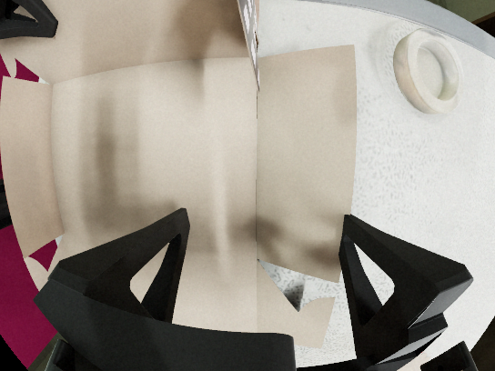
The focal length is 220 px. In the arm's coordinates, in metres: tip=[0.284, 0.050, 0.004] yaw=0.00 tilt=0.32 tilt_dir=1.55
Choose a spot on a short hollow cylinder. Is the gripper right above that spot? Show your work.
Short hollow cylinder: pixel (436, 74)
Spot straight below the gripper: (262, 209)
Offset right in the image ≈ 0.135 m
Offset up in the image ≈ 0.099 m
Image right, in the arm's axes = (cos(yaw), sin(yaw)) = (cos(0.00), sin(0.00)) = (1.000, 0.000)
Image up, in the arm's axes = (-sin(yaw), cos(yaw)) = (0.000, 1.000)
Move = offset right * image right + offset up * image up = 0.135 * (1.000, 0.000) + 0.099 * (0.000, 1.000) = (0.135, 0.099) m
Target = tip + move = (0.284, 0.050) + (0.135, 0.099) = (0.419, 0.149) m
Distance to move = sqrt(0.135^2 + 0.099^2) = 0.167 m
Lined up (within 0.02 m)? 0.167 >= 0.02, so no
